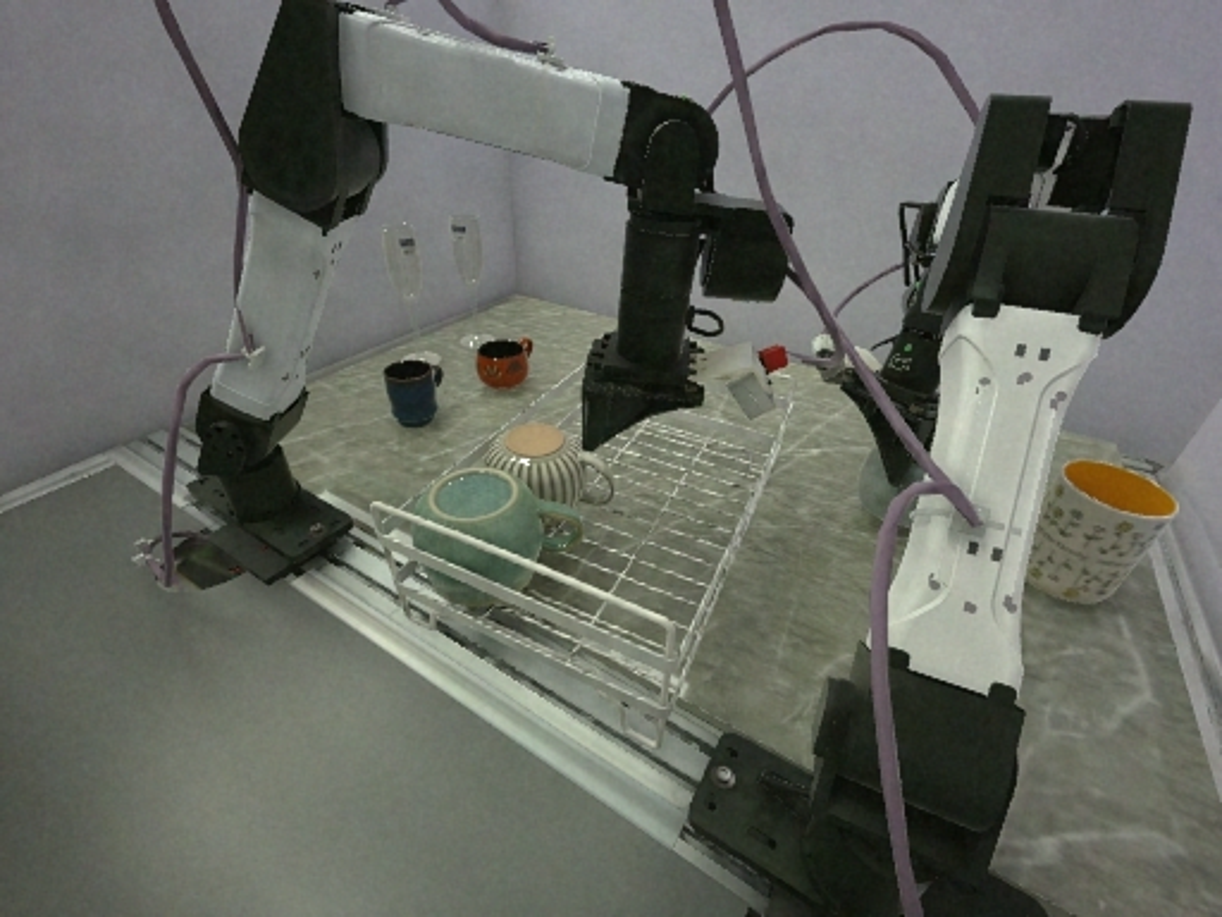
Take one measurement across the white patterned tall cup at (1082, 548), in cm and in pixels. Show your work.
True span ≈ 14.3 cm
Edges: (1053, 596), (1131, 470)
Apparent span = √((1131 − 1053)² + (596 − 470)²) = 148 px
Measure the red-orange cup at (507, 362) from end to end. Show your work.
True span ≈ 8.2 cm
Edges: (475, 362), (529, 362)
Apparent span = 529 − 475 = 54 px
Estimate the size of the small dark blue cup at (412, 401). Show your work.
True span ≈ 9.6 cm
Edges: (412, 361), (412, 427)
Apparent span = 427 − 361 = 66 px
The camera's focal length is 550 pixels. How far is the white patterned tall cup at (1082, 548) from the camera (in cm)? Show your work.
Depth = focal length × true span / apparent span = 550 × 14.3 / 148 = 53.1 cm
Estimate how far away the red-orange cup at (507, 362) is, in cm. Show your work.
Depth = focal length × true span / apparent span = 550 × 8.2 / 54 = 83.5 cm
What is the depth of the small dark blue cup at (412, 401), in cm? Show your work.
Depth = focal length × true span / apparent span = 550 × 9.6 / 66 = 80.0 cm
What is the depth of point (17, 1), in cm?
52.7
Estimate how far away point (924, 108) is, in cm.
73.7
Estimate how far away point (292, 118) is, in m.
0.345
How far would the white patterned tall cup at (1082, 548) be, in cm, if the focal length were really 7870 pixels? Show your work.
Depth = focal length × true span / apparent span = 7870 × 14.3 / 148 = 760.4 cm
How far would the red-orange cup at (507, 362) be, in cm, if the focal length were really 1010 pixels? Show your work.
Depth = focal length × true span / apparent span = 1010 × 8.2 / 54 = 153.4 cm
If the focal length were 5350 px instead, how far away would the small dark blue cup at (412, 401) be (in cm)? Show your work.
Depth = focal length × true span / apparent span = 5350 × 9.6 / 66 = 778.2 cm
